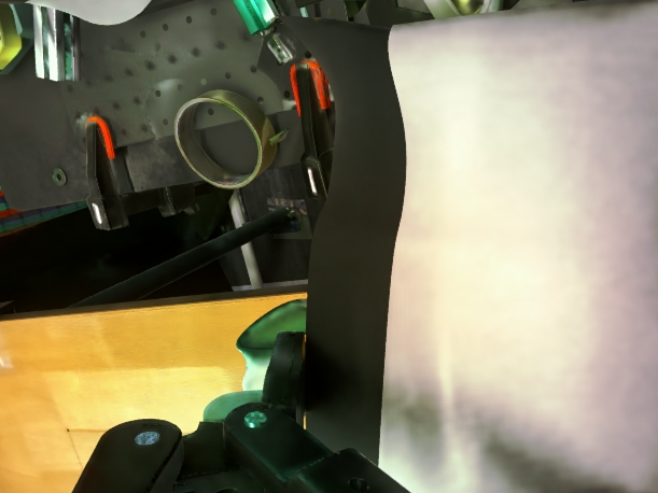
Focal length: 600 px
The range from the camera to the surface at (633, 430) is 10 centimeters.
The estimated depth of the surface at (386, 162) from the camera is 13 centimeters.
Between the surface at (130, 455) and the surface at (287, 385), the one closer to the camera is the surface at (130, 455).
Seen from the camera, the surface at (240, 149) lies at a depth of 53 centimeters.
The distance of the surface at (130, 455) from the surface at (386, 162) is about 8 centimeters.
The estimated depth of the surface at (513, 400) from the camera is 11 centimeters.
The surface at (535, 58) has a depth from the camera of 11 centimeters.
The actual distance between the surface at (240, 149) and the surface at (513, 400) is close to 45 centimeters.
